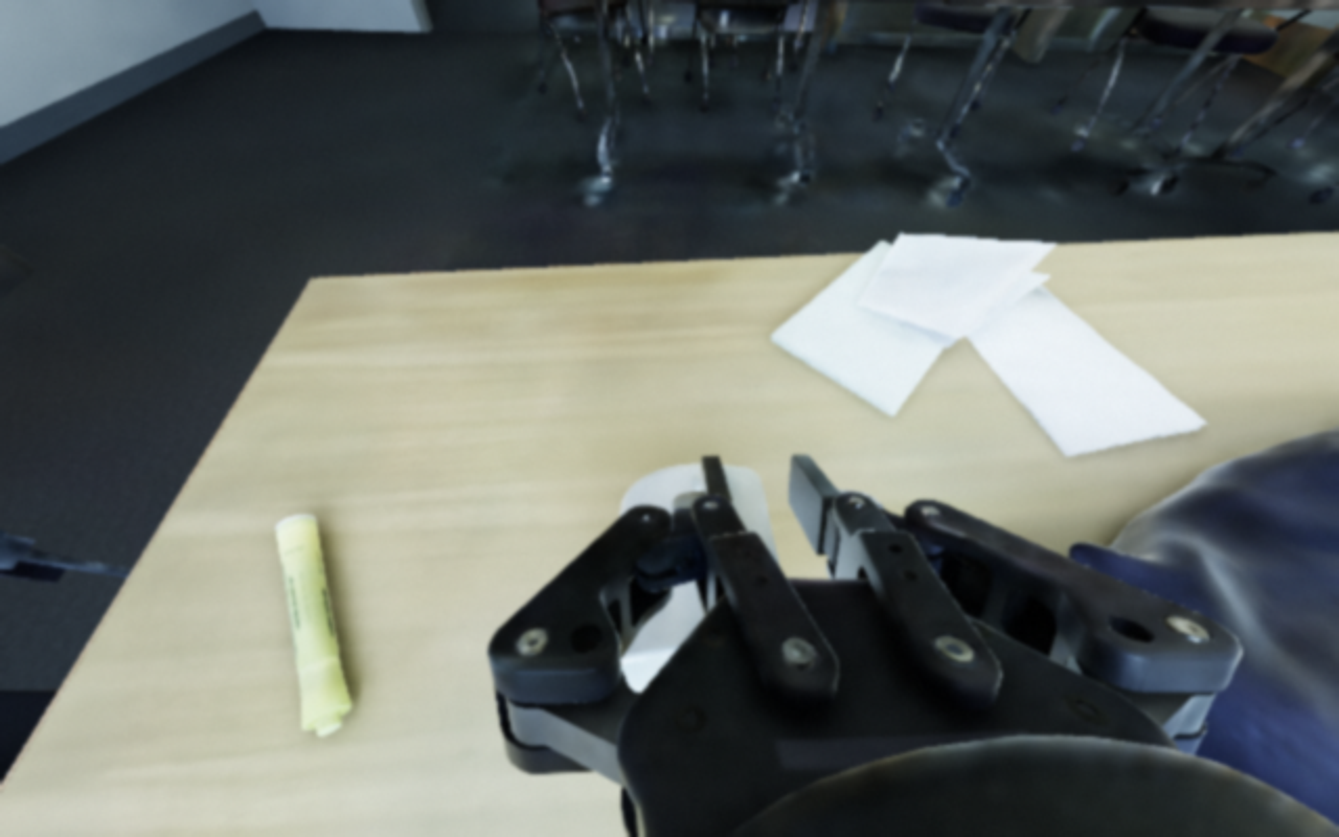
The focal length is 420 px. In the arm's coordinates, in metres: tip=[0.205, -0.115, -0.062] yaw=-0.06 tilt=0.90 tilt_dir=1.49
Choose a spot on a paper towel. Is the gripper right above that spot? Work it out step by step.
Paper towel: at (936, 285)
Spot straight below the gripper: (751, 480)
Gap right in the picture ≈ 0.203 m
Gap up in the picture ≈ 0.222 m
Picture right, in the arm's axes = (cos(yaw), sin(yaw)) = (cos(-0.06), sin(-0.06)) = (0.998, -0.060)
Picture up, in the arm's axes = (-sin(yaw), cos(yaw)) = (0.060, 0.998)
Move = gap right × picture right + gap up × picture up = 0.203 × (0.998, -0.060) + 0.222 × (0.060, 0.998) = (0.216, 0.209) m
Target = tip + move = (0.205, -0.115) + (0.216, 0.209) = (0.421, 0.094) m
Length of the move = √(0.216² + 0.209²) = 0.301 m
Lined up (within 0.02 m)? 0.301 ≥ 0.02, so no
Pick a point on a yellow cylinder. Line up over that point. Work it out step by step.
Yellow cylinder: at (319, 628)
Spot straight below the gripper: (751, 480)
Gap right in the picture ≈ -0.218 m
Gap up in the picture ≈ -0.039 m
Picture right, in the arm's axes = (cos(yaw), sin(yaw)) = (cos(-0.06), sin(-0.06)) = (0.998, -0.060)
Picture up, in the arm's axes = (-sin(yaw), cos(yaw)) = (0.060, 0.998)
Move = gap right × picture right + gap up × picture up = -0.218 × (0.998, -0.060) + (-0.039) × (0.060, 0.998) = (-0.220, -0.026) m
Target = tip + move = (0.205, -0.115) + (-0.220, -0.026) = (-0.015, -0.141) m
Length of the move = √((-0.220)² + (-0.026)²) = 0.222 m
Lined up before moving (within 0.02 m)? 0.222 ≥ 0.02, so no
